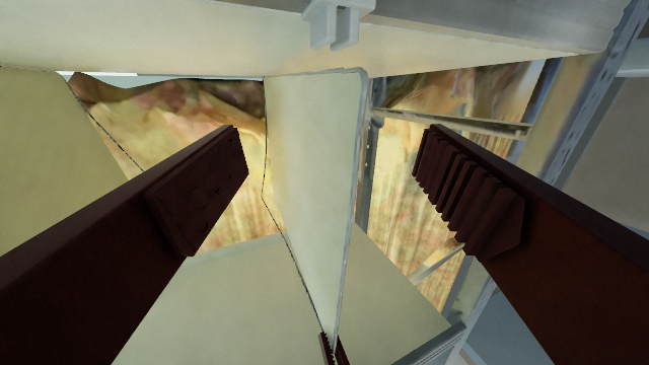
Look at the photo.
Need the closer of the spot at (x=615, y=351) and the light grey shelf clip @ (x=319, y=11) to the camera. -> The spot at (x=615, y=351).
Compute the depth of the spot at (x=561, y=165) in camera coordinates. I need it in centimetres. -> ~23.7cm.
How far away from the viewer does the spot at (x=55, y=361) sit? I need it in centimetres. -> ~2.6cm.
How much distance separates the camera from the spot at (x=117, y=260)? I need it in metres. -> ~0.034m.
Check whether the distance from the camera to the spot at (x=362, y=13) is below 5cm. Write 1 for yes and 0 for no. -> 0
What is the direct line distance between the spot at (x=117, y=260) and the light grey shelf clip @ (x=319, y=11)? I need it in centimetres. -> ~10.4cm.
